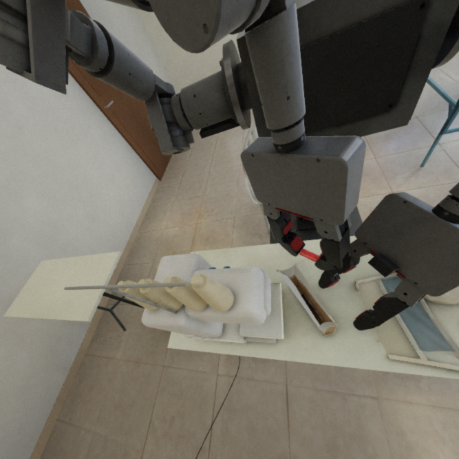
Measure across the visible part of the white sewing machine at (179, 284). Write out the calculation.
Actual size ~ 18.8 cm
Endpoints: (169, 330), (187, 254)
Size in the image = sqrt((187 - 169)**2 + (330 - 254)**2) = 78 px
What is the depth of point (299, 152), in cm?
23.7
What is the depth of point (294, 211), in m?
0.327
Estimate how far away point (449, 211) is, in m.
0.287
